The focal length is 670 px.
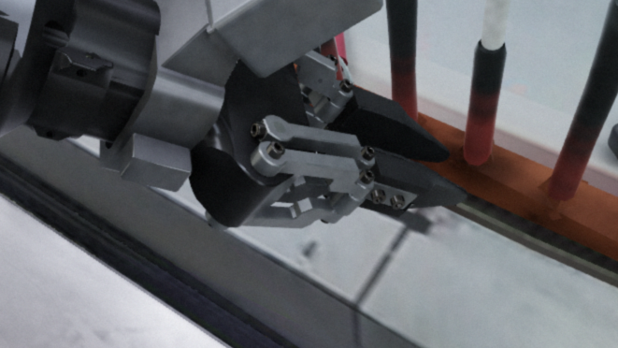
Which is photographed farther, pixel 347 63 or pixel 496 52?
pixel 347 63

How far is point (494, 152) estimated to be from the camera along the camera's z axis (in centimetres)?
41.3

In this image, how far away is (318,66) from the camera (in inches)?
10.18

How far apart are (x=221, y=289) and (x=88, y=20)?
16.62 inches

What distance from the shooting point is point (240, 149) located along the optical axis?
208 millimetres

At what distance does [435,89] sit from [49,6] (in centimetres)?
33.2

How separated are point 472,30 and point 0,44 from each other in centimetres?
38.8

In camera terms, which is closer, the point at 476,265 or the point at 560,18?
the point at 476,265

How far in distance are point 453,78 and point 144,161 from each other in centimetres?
31.9

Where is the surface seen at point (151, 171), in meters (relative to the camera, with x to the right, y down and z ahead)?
(-0.048, -0.001, 0.201)

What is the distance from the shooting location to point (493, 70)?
13.42 inches

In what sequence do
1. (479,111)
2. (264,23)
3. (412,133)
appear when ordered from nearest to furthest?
(264,23)
(412,133)
(479,111)

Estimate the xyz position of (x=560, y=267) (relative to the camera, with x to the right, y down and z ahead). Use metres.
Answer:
(0.148, 0.055, 0.397)

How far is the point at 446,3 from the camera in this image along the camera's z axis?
513 millimetres

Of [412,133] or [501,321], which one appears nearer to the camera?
[412,133]

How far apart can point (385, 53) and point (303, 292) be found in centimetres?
18.3

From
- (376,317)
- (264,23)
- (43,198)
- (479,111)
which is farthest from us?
(43,198)

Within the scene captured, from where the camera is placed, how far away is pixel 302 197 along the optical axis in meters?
0.25

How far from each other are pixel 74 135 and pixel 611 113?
14.02 inches

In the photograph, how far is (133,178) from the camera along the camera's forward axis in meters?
0.20

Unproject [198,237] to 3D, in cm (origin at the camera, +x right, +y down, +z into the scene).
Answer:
(-8.5, 4.8, 50.9)

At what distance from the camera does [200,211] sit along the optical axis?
0.45 metres

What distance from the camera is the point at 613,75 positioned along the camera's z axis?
0.30 metres
